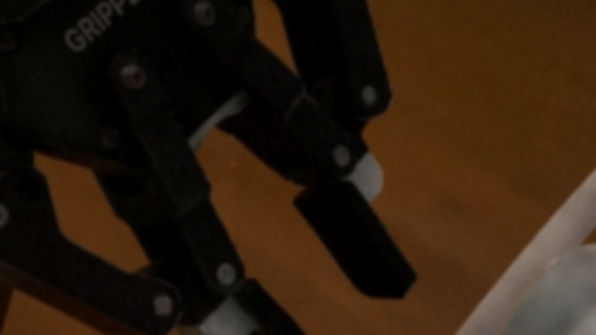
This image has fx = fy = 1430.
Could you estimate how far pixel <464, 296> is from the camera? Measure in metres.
1.48 meters.
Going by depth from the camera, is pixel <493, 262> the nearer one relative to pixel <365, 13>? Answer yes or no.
No.
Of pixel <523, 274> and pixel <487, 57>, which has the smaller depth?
Pixel <523, 274>.
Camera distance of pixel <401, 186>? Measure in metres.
1.57 meters.
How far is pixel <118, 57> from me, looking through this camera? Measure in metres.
0.34 meters.
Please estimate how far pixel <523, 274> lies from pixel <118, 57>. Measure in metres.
0.26 meters.
